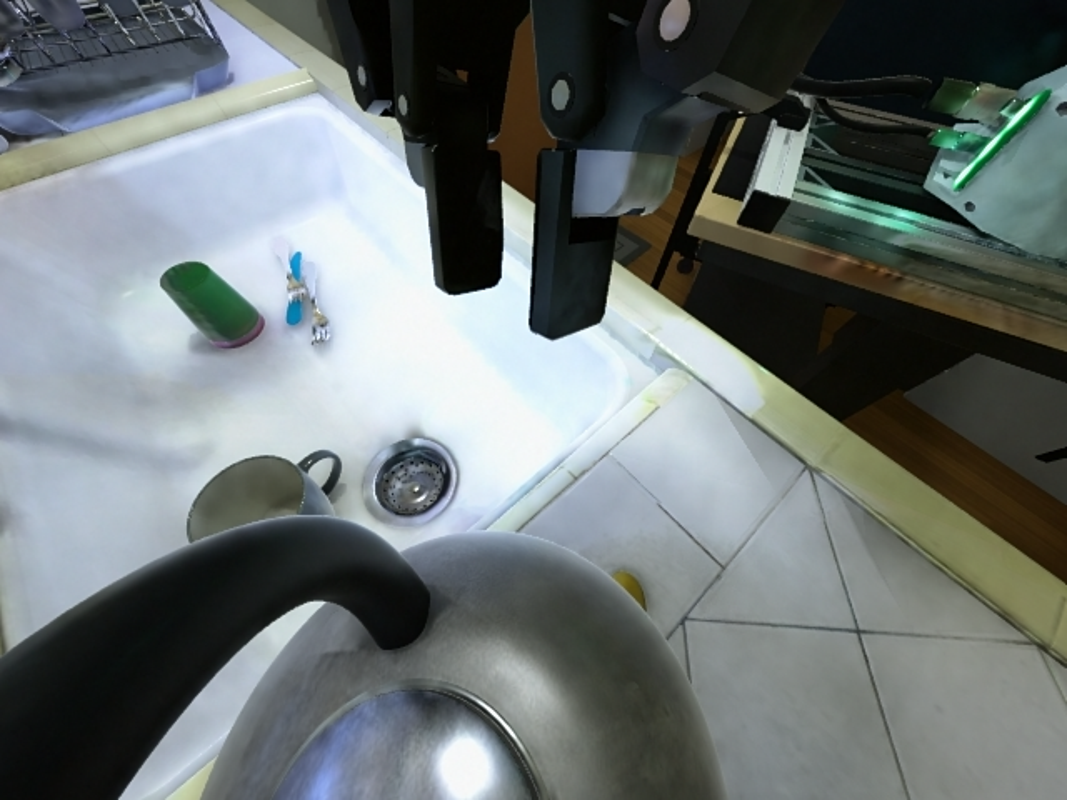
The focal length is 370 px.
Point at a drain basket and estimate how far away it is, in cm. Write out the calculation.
Position in the image: (412, 494)
Edges: (380, 485), (443, 485)
Span in the image = 443 − 380 = 63 px
True span ≈ 7.7 cm
Depth = focal length × true span / span in the image = 370 × 7.7 / 63 = 45.2 cm
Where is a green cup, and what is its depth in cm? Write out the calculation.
Position in the image: (205, 297)
Edges: (190, 319), (226, 283)
Span in the image = √((226 − 190)² + (319 − 283)²) = 51 px
True span ≈ 6.7 cm
Depth = focal length × true span / span in the image = 370 × 6.7 / 51 = 48.6 cm
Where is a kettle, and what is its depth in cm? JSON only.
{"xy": [115, 674], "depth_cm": 4.0}
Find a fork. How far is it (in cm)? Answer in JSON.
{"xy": [317, 324], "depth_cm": 56.7}
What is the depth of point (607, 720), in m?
0.10
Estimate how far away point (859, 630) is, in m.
0.23
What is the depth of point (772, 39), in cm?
4.8
